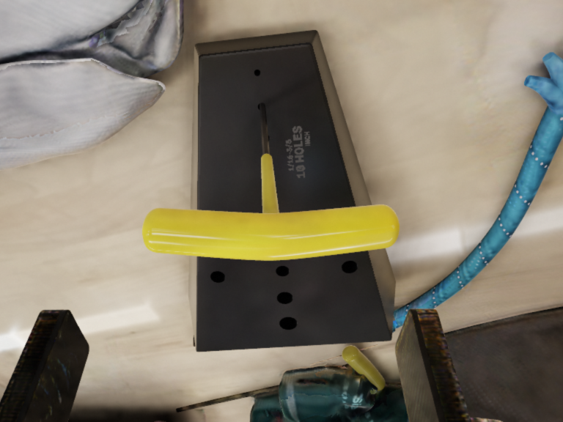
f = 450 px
Input: Tell me how far into the scene the spot at pixel (358, 311) sits, measured from the camera.
(A) 60.6 cm
(B) 6.1 cm
(C) 28.2 cm
(D) 13.1 cm
Output: (C) 28.2 cm
Input: I want to know how far the yellow hex key near (233, 240) is from the camera.
(A) 6.3 cm
(B) 13.2 cm
Output: (B) 13.2 cm
Input: I want to know how far the spot at pixel (20, 295) is from the camera.
(A) 6.4 cm
(B) 11.1 cm
(C) 33.8 cm
(D) 19.4 cm
Output: (C) 33.8 cm
Input: Figure out whether the spot at pixel (75, 289) or the spot at pixel (353, 415) is nearer the camera.
(A) the spot at pixel (75, 289)
(B) the spot at pixel (353, 415)
Output: (A) the spot at pixel (75, 289)
Input: which one closer to camera, the spot at pixel (214, 332) or the spot at pixel (444, 56)?
(A) the spot at pixel (214, 332)
(B) the spot at pixel (444, 56)
Output: (B) the spot at pixel (444, 56)
Input: The spot at pixel (510, 366) closer than 70 cm to the lens?
(A) No
(B) Yes
Output: (B) Yes
